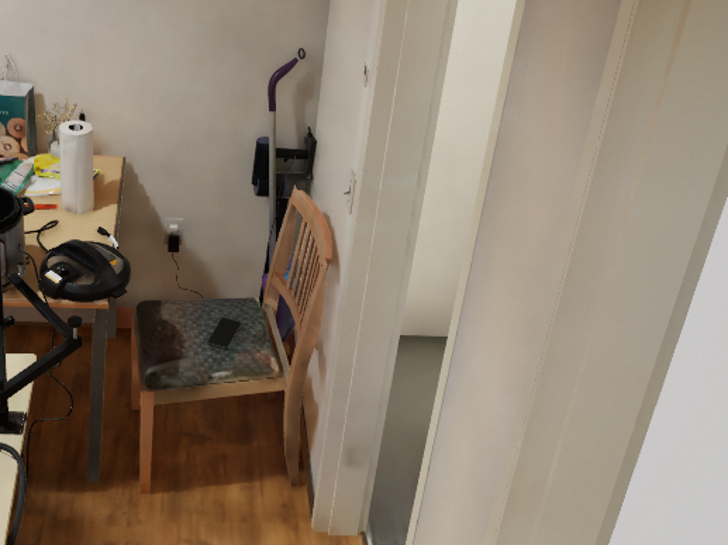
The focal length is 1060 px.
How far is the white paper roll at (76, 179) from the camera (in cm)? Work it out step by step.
Physical span ≈ 30.0 cm
Edge pixels: (75, 121), (77, 215)
Apparent span = sqrt((77 - 75)^2 + (215 - 121)^2) = 94 px
Distance = focal length * physical span / apparent span = 1060 * 30.0 / 94 = 338.3 cm
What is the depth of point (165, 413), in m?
3.74
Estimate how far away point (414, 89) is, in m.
2.56
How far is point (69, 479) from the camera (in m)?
3.43
